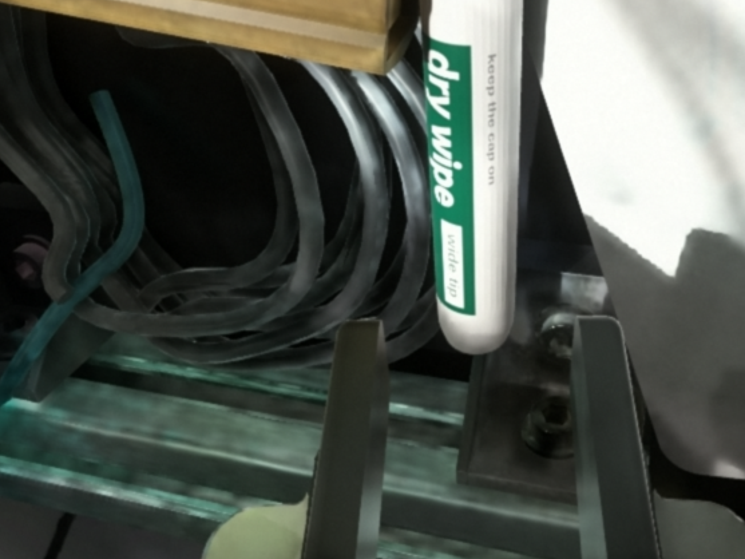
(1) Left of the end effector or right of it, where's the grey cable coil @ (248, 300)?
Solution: left
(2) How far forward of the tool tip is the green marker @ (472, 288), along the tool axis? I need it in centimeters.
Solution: about 3.0cm
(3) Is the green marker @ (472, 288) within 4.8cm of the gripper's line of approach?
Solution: yes
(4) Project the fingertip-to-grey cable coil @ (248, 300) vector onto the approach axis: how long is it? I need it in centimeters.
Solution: about 5.8cm
